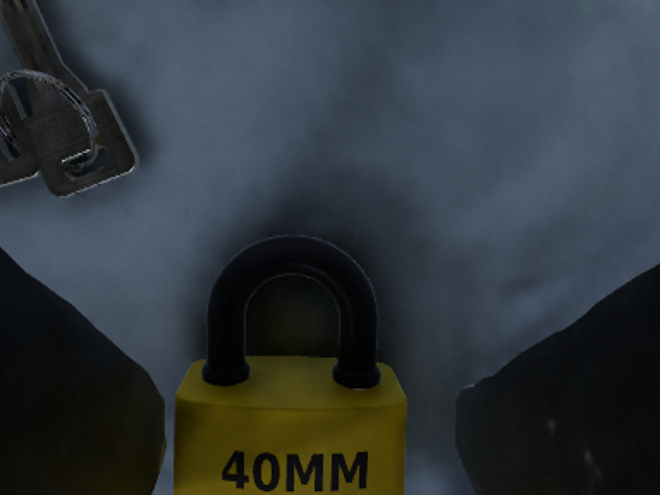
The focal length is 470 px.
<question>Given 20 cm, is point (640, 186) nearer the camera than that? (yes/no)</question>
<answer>Yes.</answer>
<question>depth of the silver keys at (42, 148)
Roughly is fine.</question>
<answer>9 cm.</answer>
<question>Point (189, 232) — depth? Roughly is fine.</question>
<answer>10 cm.</answer>
